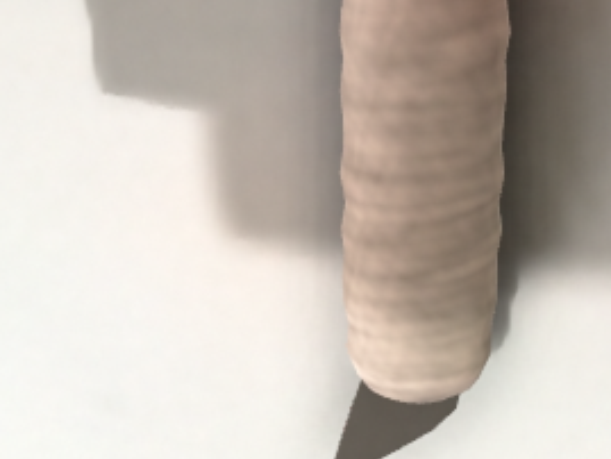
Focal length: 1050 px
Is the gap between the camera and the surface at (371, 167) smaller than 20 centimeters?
Yes.
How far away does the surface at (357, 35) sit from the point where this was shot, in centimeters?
11.0 centimeters.
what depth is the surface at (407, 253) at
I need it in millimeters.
119 millimeters.
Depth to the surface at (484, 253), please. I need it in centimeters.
12.1 centimeters.
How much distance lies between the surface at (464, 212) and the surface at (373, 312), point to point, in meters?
0.017 meters.
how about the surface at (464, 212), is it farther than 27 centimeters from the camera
No.
